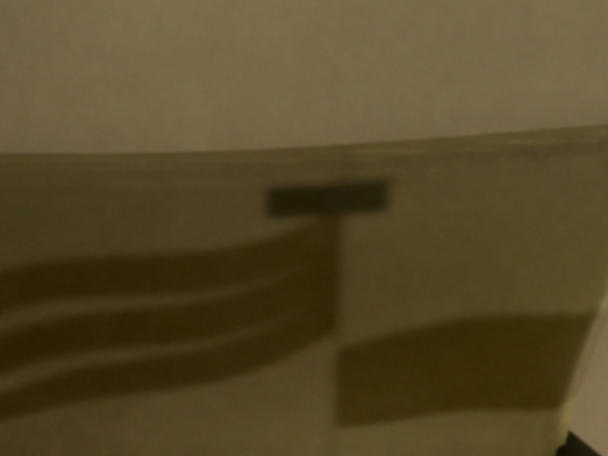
Tell me the distance between the striped sachet at 305,321 and the spot at pixel 388,148.
18 millimetres
distance from camera to the striped sachet at 305,321?
83 millimetres
Which of these two is further from the camera: the spot at pixel 388,148, the spot at pixel 444,436?
the spot at pixel 444,436
camera to the spot at pixel 572,204 distance pls
80 millimetres
Judge whether the spot at pixel 606,92 lies more than 67 millimetres away from the camera. (yes/no)
yes
How far is the spot at pixel 438,157 to the spot at pixel 564,236?
15 millimetres
Looking at this photo, what's the depth of the spot at pixel 438,157?
74 millimetres
The spot at pixel 564,236 is less than 50 millimetres from camera, true? (yes/no)
no
